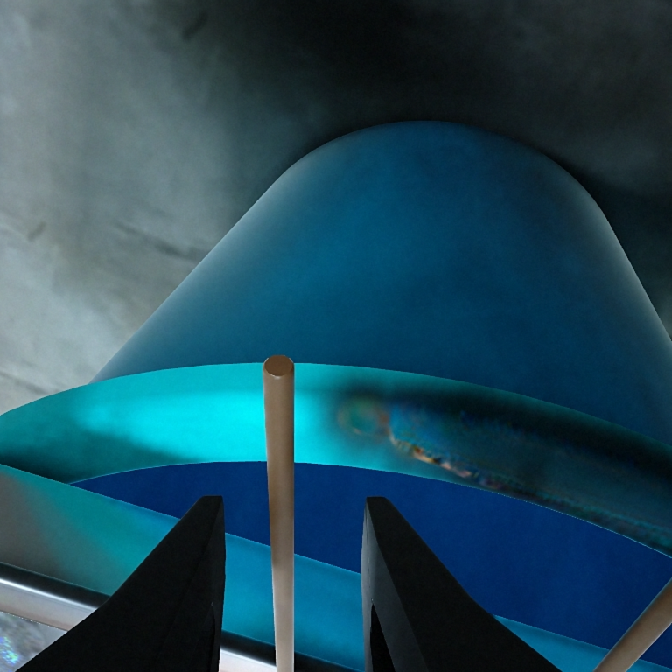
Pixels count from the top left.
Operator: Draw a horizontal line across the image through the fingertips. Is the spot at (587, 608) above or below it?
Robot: below
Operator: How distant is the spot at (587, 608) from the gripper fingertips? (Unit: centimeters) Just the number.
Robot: 38.9
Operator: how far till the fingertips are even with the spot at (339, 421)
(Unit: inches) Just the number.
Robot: 2.2
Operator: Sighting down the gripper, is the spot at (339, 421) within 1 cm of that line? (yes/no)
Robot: no
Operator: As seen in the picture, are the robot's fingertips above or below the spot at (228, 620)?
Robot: above
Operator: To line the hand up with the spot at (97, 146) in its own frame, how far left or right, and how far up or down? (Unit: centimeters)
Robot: left by 13.3, down by 5.3
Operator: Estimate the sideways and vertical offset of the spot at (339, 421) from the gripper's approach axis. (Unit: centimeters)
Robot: right by 0.9, down by 2.0
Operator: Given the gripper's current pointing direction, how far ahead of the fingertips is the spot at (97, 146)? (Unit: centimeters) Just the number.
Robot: 42.0
